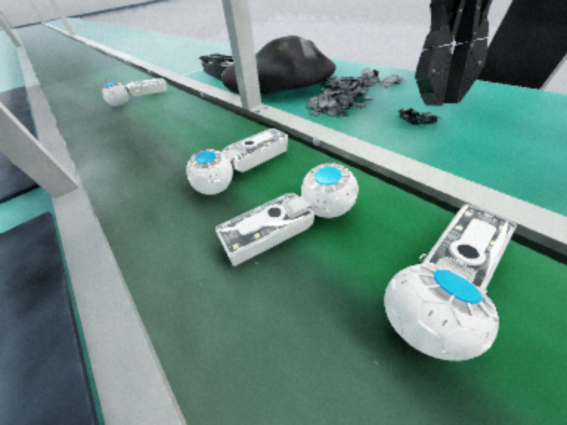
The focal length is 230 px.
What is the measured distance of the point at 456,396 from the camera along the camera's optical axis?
181 millimetres

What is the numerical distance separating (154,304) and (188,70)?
83.4cm

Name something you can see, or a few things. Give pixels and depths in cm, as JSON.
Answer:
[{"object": "black mesh bag", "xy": [278, 70], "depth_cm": 47.6}, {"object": "white gadget", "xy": [211, 171], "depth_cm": 29.2}]

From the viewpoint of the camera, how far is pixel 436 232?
281mm

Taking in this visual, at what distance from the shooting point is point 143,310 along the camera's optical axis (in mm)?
211

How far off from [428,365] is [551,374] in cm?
8.1

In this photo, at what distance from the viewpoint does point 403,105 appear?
0.475 meters

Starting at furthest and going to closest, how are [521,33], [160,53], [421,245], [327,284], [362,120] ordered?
[160,53]
[521,33]
[362,120]
[421,245]
[327,284]

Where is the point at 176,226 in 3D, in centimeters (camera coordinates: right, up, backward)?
(-14.6, -1.8, -28.5)

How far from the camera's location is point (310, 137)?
0.411 metres

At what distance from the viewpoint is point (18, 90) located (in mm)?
697

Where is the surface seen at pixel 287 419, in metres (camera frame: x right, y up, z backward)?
(0.000, -0.149, -0.165)

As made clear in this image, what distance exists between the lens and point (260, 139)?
0.359 meters

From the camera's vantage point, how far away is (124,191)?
1.101 ft

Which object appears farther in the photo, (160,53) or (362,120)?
(160,53)

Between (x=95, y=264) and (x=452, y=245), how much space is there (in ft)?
1.200

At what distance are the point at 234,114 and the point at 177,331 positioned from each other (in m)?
0.461

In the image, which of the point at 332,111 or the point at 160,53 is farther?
the point at 160,53
